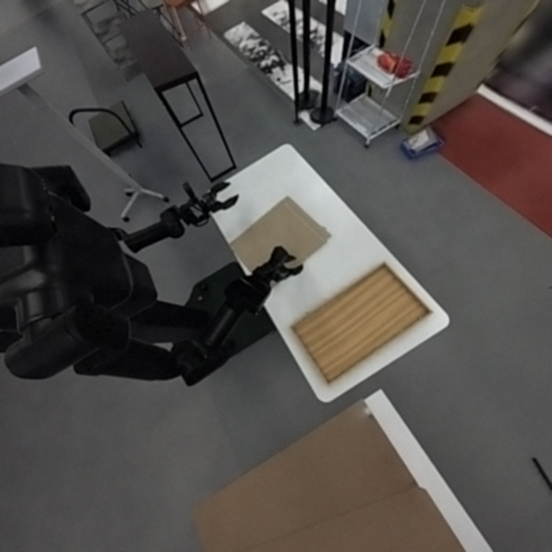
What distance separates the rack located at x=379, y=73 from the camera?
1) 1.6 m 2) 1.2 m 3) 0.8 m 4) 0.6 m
1
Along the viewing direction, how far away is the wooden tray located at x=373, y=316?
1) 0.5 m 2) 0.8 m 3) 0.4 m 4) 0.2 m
2
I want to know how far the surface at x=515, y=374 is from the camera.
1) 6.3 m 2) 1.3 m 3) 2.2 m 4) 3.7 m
2
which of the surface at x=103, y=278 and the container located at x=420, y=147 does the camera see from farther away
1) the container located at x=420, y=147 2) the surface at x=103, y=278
1
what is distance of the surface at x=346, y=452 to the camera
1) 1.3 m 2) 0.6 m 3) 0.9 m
1
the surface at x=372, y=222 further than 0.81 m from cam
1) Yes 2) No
1
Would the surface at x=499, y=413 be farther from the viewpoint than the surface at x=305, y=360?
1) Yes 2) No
1
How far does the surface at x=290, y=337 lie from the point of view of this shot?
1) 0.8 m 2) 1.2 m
1
